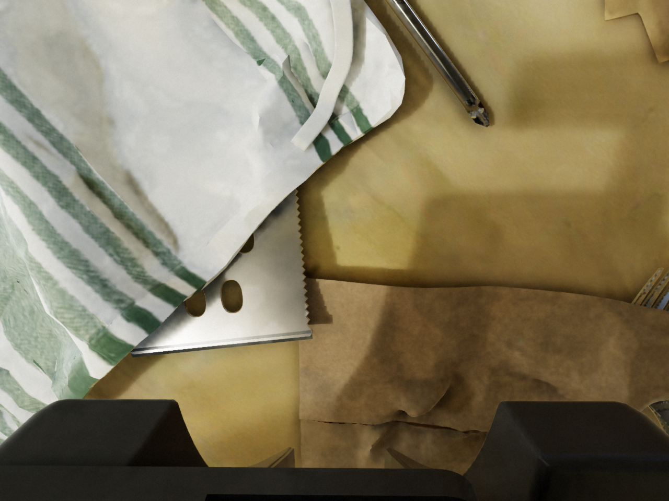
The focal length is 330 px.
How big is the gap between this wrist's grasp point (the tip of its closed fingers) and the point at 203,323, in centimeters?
8.2

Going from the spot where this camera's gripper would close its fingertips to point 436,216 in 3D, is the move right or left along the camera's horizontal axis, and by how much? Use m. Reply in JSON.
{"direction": "right", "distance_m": 0.046}

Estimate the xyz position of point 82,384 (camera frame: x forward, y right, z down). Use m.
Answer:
(0.135, -0.103, 0.055)

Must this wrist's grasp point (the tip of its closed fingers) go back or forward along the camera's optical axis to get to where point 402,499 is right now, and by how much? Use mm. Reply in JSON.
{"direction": "back", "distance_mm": 108}

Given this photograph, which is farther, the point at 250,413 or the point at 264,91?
the point at 250,413

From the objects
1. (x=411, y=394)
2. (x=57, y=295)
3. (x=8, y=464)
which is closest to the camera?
(x=8, y=464)

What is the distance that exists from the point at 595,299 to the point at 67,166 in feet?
0.713

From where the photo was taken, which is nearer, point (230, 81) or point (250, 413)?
point (230, 81)

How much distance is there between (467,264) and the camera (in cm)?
15.8

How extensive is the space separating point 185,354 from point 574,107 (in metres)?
0.218

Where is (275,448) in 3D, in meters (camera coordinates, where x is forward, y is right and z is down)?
(0.182, -0.033, 0.109)

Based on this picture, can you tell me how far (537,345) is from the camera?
149mm

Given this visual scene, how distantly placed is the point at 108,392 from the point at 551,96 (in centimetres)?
26.3

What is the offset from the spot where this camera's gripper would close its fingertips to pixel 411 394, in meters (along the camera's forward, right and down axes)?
(0.018, 0.035, -0.019)

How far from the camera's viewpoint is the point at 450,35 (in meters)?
0.141

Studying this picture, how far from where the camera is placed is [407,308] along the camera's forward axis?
14.9 centimetres

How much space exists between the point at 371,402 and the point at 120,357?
0.113 meters

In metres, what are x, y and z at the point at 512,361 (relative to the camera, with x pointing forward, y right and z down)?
(0.157, 0.084, 0.053)

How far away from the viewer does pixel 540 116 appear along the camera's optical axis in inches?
5.70

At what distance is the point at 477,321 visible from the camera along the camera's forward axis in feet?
0.500

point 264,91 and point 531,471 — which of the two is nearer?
point 531,471

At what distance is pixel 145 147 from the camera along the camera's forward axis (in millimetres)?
135

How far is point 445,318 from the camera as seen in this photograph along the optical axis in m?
0.150

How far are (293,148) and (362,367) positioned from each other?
4.18 inches

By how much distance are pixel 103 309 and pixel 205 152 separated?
0.233 feet

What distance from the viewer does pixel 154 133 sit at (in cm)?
13.6

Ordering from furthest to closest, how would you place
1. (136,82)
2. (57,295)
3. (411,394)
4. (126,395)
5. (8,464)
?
(126,395), (411,394), (136,82), (57,295), (8,464)
